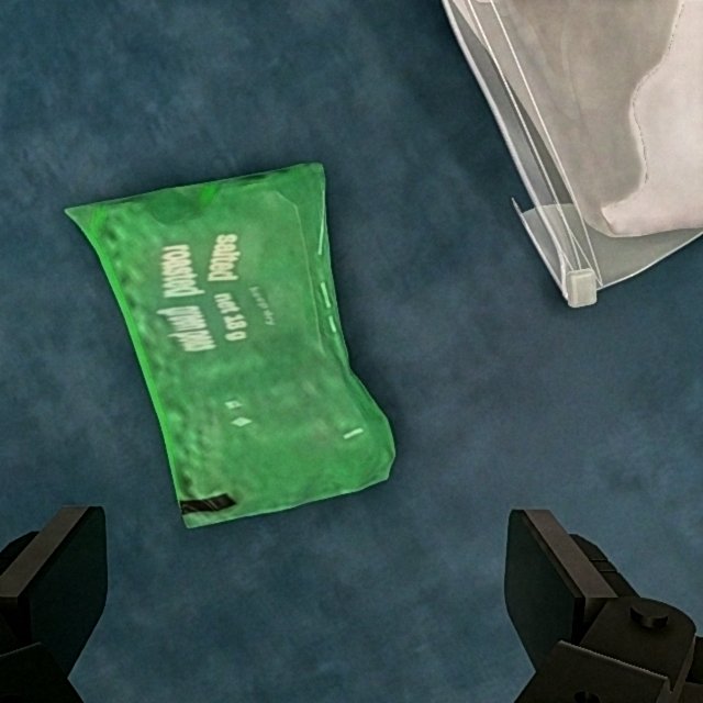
Q1. the depth at the green sachet at column 226, row 271 (inches)? Return JSON.
A1. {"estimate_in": 8.0}

Q2. the depth at the white plastic bag at column 603, row 51 (inches)? Return JSON.
A2. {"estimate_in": 6.5}

Q3. the depth at the spot at pixel column 187, row 264 (inches)? Return JSON.
A3. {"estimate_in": 8.0}

Q4. the depth at the spot at pixel column 64, row 701 (inches)? Return JSON.
A4. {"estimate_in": 2.9}

Q5. the depth at the spot at pixel column 115, row 205 (inches)? Return JSON.
A5. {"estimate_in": 8.0}

